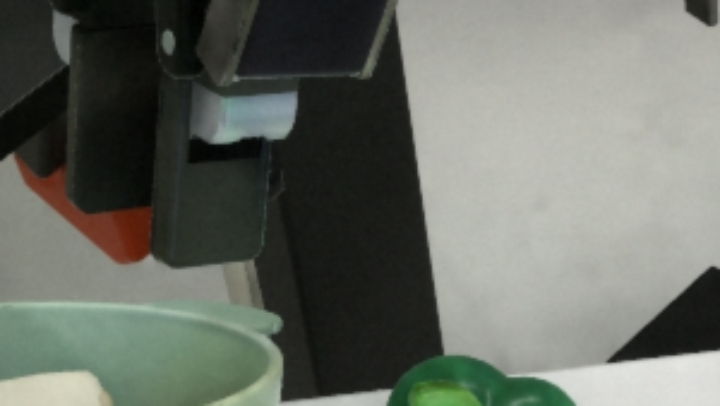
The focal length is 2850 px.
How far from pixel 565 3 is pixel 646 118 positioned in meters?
0.122

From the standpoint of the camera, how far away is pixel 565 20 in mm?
1975

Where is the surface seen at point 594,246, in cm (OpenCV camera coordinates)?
(15.1, 2.8, 184.4)

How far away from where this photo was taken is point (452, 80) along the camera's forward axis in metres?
1.949

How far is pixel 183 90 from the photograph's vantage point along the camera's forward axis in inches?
20.69

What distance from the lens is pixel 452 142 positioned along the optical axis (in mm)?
1913

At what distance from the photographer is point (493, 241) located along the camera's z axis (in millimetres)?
1854

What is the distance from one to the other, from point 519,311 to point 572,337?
40 millimetres

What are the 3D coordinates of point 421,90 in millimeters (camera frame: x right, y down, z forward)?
(42, -77, 1946)

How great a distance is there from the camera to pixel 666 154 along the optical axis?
1888 mm

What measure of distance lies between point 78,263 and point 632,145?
1.230 ft

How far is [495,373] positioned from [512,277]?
1.219 meters

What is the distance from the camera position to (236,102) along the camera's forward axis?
1.698 ft

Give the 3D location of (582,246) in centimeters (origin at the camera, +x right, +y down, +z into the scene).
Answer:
(14.4, 2.8, 184.5)

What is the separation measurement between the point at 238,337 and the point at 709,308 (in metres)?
1.074

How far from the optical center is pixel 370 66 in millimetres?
518

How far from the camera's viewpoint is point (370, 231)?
129.3cm
